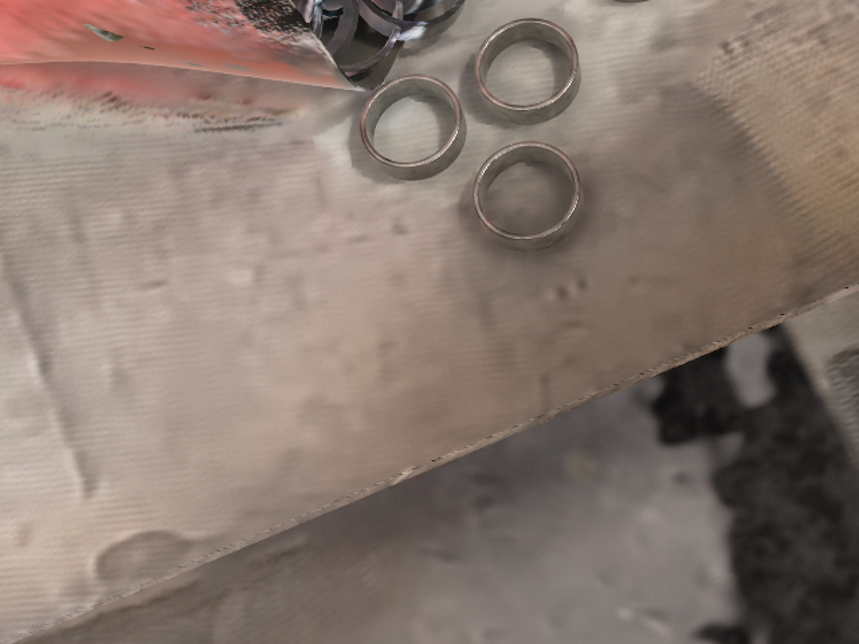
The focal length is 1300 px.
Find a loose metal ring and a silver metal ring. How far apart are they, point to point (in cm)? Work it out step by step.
Loose metal ring: at (399, 172), depth ≈ 47.1 cm
Silver metal ring: at (514, 157), depth ≈ 46.5 cm
Difference in the image plane ≈ 4.2 cm
Depth difference = 47.1 - 46.5 = 0.6 cm
Straight-line distance = √(difference in the image plane² + depth difference²) = √(4.2² + 0.6²) = 4.2 cm
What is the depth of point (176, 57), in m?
0.456
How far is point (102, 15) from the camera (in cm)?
42.7
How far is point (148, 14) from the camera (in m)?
0.416
